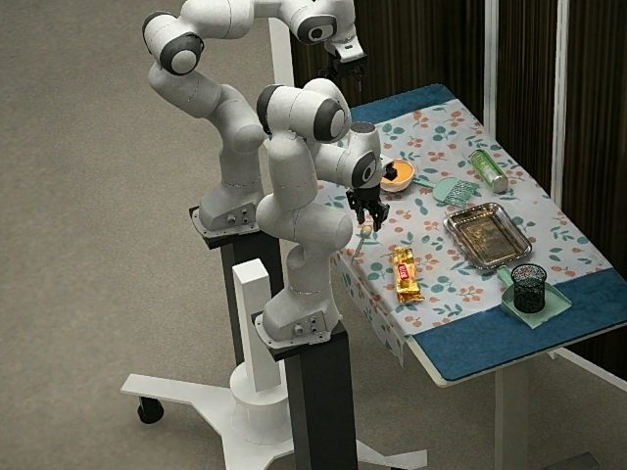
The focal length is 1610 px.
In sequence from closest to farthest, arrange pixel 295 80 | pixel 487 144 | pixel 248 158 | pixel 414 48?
pixel 248 158 → pixel 487 144 → pixel 414 48 → pixel 295 80

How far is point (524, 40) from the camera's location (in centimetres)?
470.3

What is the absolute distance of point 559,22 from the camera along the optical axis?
434.9 centimetres

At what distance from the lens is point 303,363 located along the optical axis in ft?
13.91

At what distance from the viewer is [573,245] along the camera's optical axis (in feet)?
14.57

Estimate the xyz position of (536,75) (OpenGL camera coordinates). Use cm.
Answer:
(64.6, 46.1, -466.6)

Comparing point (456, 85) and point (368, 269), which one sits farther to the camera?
point (456, 85)

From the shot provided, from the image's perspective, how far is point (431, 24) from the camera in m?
5.05

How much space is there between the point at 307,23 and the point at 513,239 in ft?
2.74

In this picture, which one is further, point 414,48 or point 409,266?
point 414,48

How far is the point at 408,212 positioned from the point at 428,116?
1.543 ft

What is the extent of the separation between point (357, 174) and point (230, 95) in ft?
1.52

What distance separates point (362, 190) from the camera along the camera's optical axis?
4.30 m

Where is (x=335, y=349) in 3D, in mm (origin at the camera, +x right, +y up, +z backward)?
(58, -302, -4255)

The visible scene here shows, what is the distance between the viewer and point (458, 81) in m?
5.14

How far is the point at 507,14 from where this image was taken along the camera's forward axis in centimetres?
480.2

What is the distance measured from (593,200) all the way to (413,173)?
0.53m
